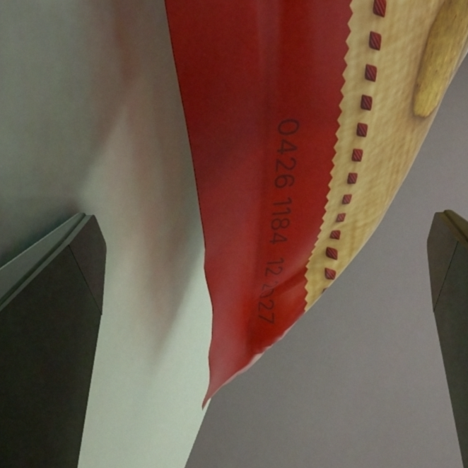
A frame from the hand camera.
**How far across, left or right, is the red chips bag located at (x=333, y=109) from the jaws (inches)?**
0.6 to the right

**Relative to where the hand is now, is the point at (x=333, y=78) left or right?**
right

**L/R offset to the point at (x=450, y=35) from the tips (inches)?**
1.6 to the right

**How far ahead of the fingertips is the red chips bag located at (x=333, y=109), measured along the gripper's pointing direction (inches)?**
0.9

**Report the distance the point at (x=222, y=117) lies ahead of the fingertips along the gripper's heading. (Unit: inches)**
0.5

**Tell me whether the jaws would still fall short of the point at (x=450, y=35) once pushed 0.95 inches along their axis.**
Yes

